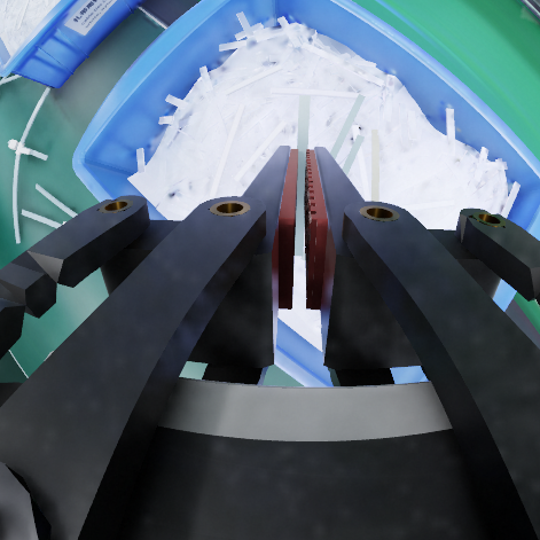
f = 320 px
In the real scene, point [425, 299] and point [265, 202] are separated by 4.1 cm, point to point.
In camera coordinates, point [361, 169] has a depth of 16.6 cm.
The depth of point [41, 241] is 3.6 cm.
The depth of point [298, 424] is 2.2 cm.
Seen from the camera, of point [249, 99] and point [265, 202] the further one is point [249, 99].
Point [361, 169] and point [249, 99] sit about 8.2 cm from each other.
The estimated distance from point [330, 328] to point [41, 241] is 4.6 cm.
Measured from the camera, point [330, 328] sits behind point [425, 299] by 2.4 cm.
